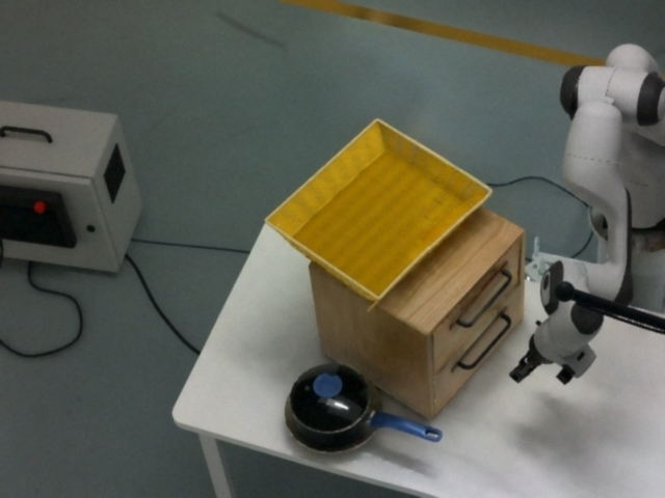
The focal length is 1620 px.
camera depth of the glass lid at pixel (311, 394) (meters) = 3.5
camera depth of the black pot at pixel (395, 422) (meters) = 3.4
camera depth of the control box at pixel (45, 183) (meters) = 4.5
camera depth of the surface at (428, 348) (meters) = 3.3
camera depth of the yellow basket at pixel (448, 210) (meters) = 3.4
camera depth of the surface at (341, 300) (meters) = 3.4
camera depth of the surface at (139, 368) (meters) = 4.6
